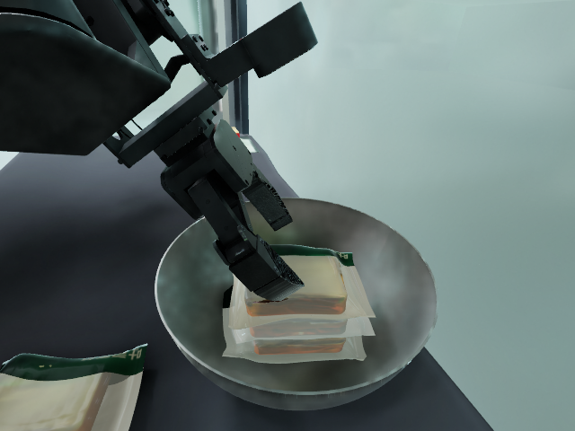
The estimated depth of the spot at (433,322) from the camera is 10 inches.
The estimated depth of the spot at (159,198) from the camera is 28 inches.
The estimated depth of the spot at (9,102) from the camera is 5 inches.
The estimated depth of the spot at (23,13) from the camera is 4 inches.
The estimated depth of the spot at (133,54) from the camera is 6 inches.
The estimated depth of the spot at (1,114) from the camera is 5 inches.
